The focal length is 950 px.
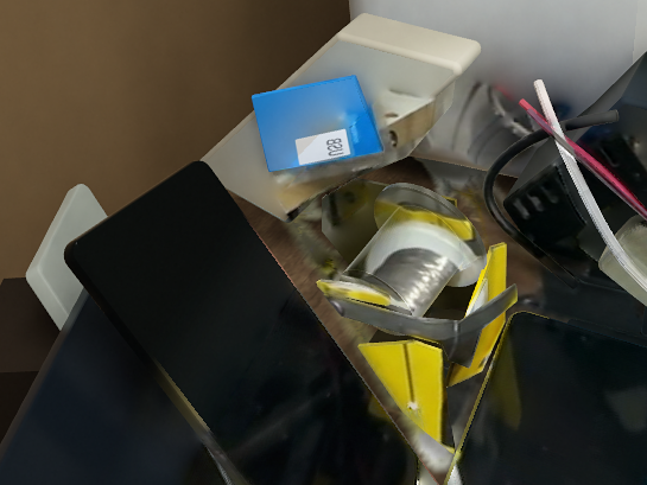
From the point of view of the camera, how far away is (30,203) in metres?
0.48

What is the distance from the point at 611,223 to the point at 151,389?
25.8 centimetres

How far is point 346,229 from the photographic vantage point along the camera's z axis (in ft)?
1.60

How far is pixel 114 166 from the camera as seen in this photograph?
53.8 centimetres

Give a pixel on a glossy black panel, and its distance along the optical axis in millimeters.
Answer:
(249,345), 313 millimeters

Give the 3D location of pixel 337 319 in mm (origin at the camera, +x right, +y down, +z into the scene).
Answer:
(7, 40, 494)

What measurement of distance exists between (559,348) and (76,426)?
241 millimetres

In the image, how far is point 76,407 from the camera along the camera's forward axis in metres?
0.29

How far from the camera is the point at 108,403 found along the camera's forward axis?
0.988ft

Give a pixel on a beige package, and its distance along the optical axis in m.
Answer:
[340,101], 0.456 m

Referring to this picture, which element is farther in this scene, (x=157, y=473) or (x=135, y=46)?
(x=135, y=46)

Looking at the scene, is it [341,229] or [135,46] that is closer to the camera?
[341,229]

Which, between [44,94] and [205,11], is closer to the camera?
[44,94]

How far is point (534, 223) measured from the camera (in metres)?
0.49

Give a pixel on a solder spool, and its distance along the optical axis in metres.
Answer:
(398, 286), 0.387 metres

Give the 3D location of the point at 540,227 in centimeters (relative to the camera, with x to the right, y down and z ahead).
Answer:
(11.4, -0.8, 49.2)

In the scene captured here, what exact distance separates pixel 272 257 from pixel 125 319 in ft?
0.20

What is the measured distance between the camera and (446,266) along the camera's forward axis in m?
0.40

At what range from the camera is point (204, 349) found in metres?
0.30

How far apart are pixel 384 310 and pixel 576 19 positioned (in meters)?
0.21
